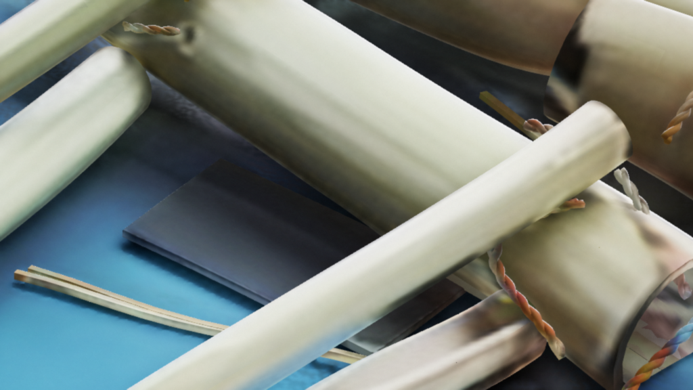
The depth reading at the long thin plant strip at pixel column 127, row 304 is 16.0 inches.
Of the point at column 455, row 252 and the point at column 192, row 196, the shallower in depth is the point at column 455, row 252.
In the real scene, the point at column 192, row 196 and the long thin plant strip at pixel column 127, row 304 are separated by 1.7 inches, point to point.
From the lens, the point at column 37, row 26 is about 16.7 inches away.
